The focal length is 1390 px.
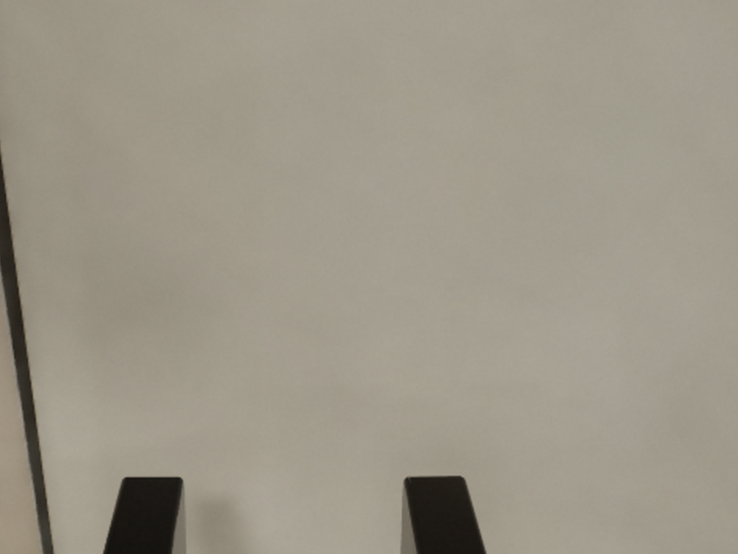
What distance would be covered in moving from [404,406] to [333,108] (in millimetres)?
47

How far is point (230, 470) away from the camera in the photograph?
209 millimetres

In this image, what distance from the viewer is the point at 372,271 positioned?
17.6 centimetres

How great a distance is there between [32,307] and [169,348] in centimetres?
2.2

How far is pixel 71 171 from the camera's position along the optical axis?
18.1 cm

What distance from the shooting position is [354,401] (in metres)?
0.19

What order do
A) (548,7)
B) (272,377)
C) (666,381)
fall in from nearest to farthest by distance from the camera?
1. (548,7)
2. (666,381)
3. (272,377)

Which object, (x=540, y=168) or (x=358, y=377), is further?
(x=358, y=377)

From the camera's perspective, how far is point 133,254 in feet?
0.61

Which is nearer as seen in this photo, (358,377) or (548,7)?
(548,7)

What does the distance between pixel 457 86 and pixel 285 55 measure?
0.067 feet

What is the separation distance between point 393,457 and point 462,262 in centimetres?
3.8

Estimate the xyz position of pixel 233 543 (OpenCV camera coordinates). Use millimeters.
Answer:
(-22, 42, 220)

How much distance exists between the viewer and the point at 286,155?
0.554ft

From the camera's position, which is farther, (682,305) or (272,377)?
(272,377)

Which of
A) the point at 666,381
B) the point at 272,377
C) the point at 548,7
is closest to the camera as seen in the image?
the point at 548,7

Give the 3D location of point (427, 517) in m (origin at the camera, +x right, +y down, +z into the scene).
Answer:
(0.006, 0.026, 0.151)

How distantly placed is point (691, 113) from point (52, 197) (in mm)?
84

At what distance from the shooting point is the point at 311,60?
159 mm

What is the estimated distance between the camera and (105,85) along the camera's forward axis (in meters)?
0.17

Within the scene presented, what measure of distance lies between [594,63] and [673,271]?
0.093ft

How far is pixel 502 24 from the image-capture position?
0.15 meters

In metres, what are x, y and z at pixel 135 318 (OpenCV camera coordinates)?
(-0.033, 0.006, 0.194)
